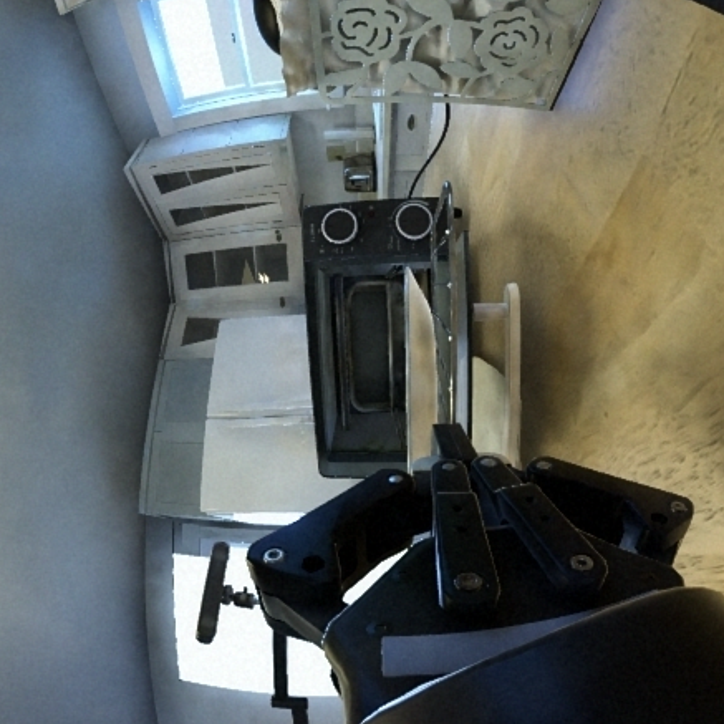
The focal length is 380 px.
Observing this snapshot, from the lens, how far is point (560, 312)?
0.235 meters

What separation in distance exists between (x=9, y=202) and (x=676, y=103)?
1.931 meters

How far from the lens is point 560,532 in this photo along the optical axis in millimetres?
74

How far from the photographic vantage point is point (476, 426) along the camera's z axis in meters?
0.394

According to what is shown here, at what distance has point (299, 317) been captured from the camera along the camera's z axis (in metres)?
1.783

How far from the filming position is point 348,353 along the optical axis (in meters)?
0.662

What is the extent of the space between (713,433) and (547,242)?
181mm

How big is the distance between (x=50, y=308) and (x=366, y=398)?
164.4 cm

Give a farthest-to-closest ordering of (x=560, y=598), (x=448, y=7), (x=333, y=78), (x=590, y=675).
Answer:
(x=333, y=78) > (x=448, y=7) > (x=560, y=598) > (x=590, y=675)

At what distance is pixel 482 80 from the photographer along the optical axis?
179 millimetres

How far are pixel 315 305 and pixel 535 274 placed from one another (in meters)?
0.279

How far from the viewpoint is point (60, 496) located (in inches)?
51.41

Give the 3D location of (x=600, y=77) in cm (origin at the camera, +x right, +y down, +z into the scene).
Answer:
(13.0, -15.6, 13.5)

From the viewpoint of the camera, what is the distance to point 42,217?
47.99 inches

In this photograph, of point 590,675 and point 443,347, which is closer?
point 590,675

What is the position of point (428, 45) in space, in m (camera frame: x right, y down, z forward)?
(0.036, -0.176, 0.156)

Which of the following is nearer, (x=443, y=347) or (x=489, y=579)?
(x=489, y=579)

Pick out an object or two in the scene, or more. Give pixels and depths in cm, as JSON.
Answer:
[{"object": "white plate", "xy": [423, 419], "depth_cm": 20.8}]
